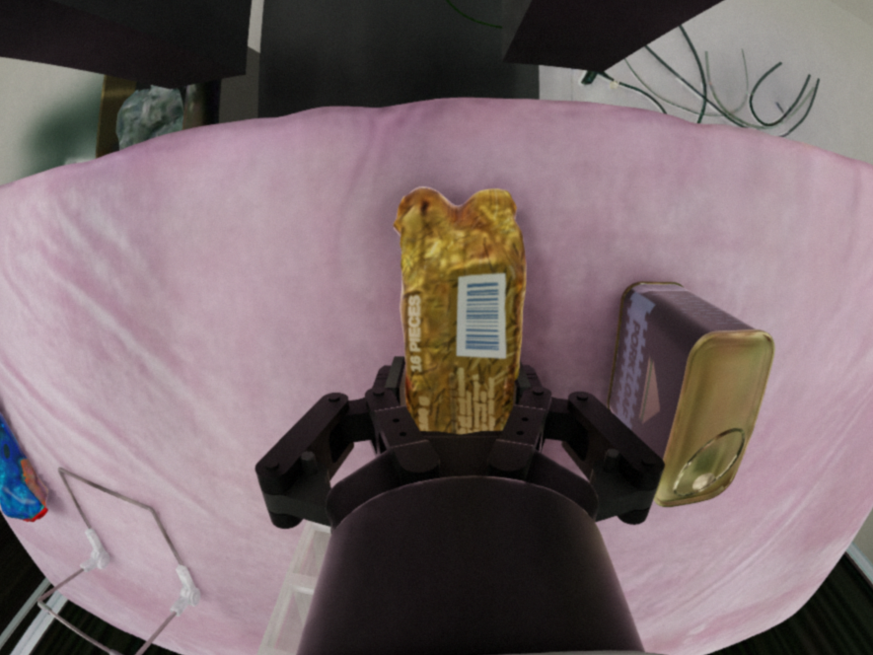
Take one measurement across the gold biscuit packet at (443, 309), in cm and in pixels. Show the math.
Real span ≈ 5.2 cm
Edges: (400, 313), (523, 304)
Span in the image = √((523 − 400)² + (313 − 304)²) = 123 px
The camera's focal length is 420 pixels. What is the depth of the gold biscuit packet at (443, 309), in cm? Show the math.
Depth = focal length × real span ÷ span in the image = 420 × 5.2 ÷ 123 = 17.8 cm
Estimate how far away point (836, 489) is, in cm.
29.3
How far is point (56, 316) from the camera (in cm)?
23.9
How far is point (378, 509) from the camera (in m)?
0.081
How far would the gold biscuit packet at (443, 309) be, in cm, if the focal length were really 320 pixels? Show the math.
Depth = focal length × real span ÷ span in the image = 320 × 5.2 ÷ 123 = 13.5 cm
